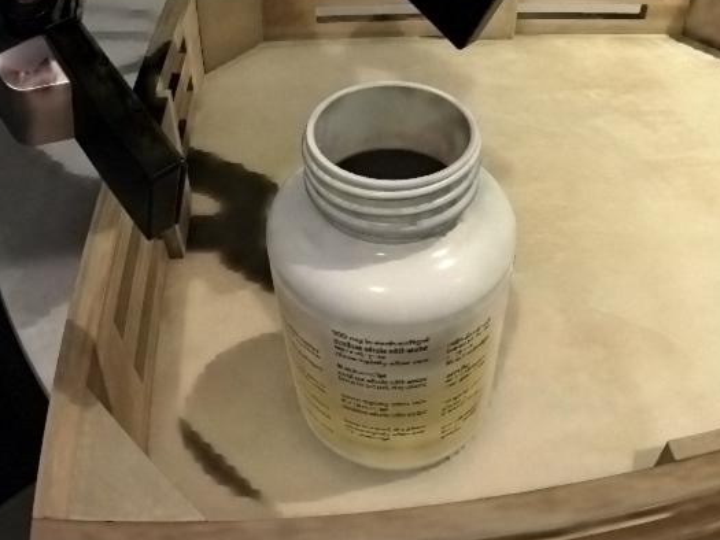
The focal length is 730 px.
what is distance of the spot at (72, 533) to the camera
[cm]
13.4
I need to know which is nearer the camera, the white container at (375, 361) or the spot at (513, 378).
white container at (375, 361)
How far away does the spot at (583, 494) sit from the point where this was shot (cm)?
13.7
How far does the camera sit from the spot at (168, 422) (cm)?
20.8
